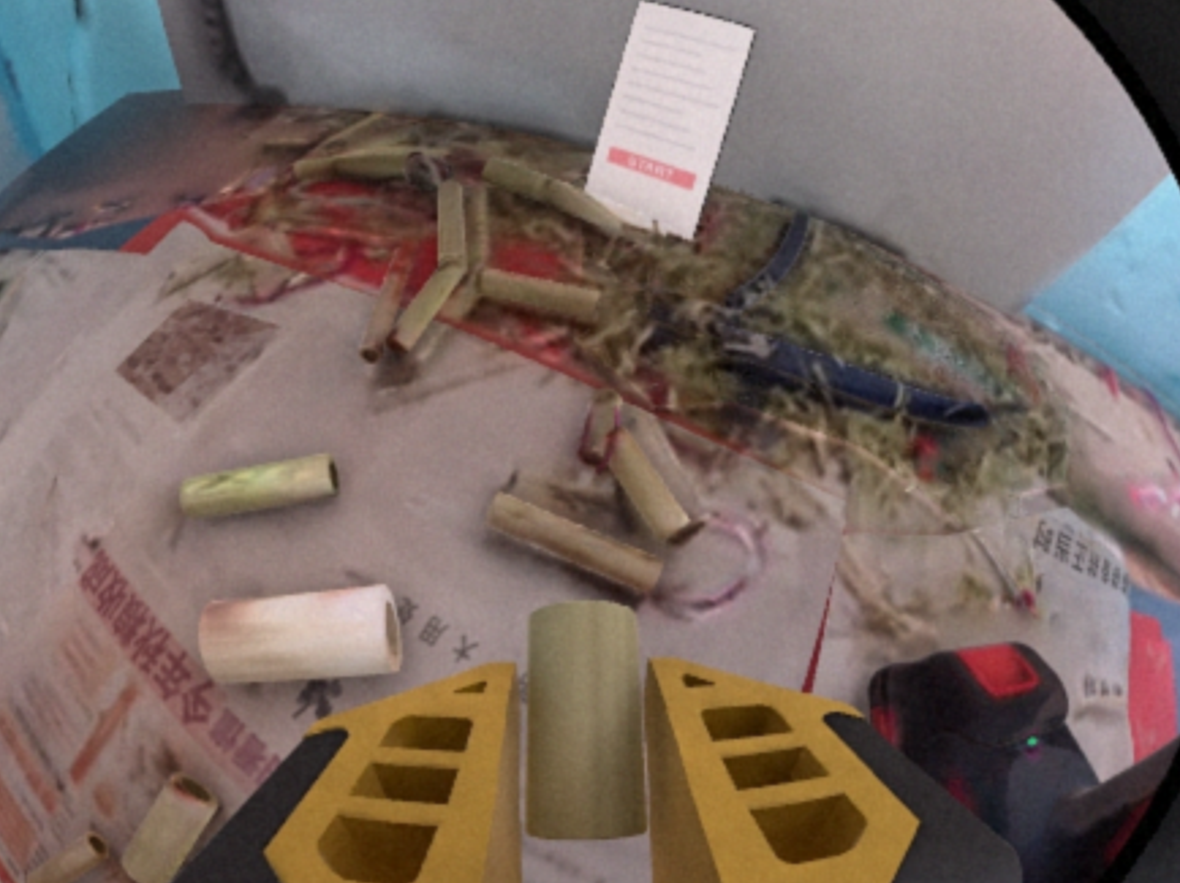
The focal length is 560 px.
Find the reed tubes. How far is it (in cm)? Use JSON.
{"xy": [572, 539], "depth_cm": 19.9}
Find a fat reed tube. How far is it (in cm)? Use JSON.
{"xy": [289, 628], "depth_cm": 15.8}
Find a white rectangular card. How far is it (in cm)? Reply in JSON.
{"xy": [672, 110], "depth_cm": 28.5}
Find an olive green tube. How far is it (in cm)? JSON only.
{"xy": [607, 789], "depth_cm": 7.1}
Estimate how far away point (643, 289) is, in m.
0.28
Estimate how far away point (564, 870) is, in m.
0.15
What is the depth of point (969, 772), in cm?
12.8
